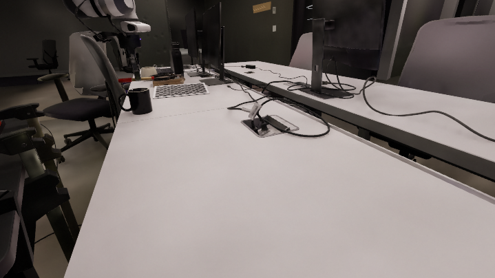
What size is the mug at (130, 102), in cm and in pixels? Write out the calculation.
Physical span ~ 12.5 cm
Endpoints: (119, 104), (150, 99)
Span in the image = sqrt((150 - 119)**2 + (104 - 99)**2) = 31 px
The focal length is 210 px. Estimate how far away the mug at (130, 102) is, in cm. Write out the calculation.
Distance = focal length * physical span / span in the image = 210 * 12.5 / 31 = 84.7 cm
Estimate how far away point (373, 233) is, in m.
0.33
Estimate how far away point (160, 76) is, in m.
1.52
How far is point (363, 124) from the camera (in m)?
0.77
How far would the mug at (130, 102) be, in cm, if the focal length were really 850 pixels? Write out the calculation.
Distance = focal length * physical span / span in the image = 850 * 12.5 / 31 = 342.7 cm
